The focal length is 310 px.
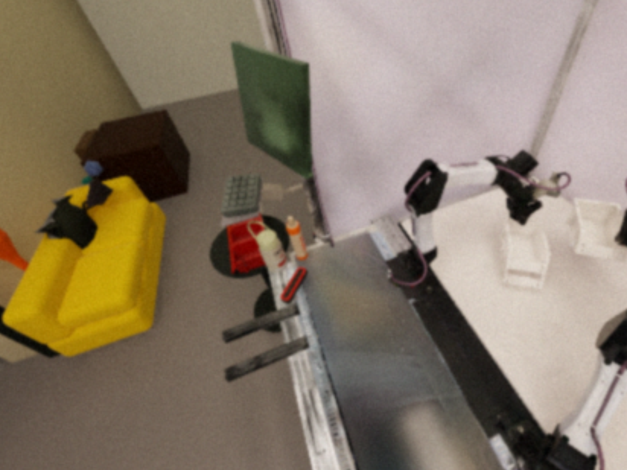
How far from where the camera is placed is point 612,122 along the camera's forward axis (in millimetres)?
903

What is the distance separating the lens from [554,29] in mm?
885

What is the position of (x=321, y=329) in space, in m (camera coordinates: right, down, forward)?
(0.048, 0.297, 1.030)

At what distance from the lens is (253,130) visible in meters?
0.924

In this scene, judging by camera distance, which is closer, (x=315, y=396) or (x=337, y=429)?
(x=337, y=429)

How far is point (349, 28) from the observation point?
2.533 ft

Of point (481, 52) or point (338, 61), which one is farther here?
point (481, 52)

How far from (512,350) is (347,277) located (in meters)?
0.568

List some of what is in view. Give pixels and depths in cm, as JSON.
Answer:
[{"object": "drinking bottle", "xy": [273, 254], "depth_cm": 114.3}, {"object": "white bin", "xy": [592, 227], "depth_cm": 82.7}]

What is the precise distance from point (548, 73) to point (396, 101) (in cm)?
65.6

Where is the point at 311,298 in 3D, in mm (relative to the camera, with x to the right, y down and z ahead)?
(14, 215, 1113)

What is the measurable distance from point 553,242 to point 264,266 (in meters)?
1.189

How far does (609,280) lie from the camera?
90.0 cm

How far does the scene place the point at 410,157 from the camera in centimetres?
112.8

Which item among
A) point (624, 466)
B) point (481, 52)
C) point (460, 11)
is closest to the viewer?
point (624, 466)

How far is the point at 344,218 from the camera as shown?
4.169 ft

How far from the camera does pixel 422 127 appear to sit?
3.420ft

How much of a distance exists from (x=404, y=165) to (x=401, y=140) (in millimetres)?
116
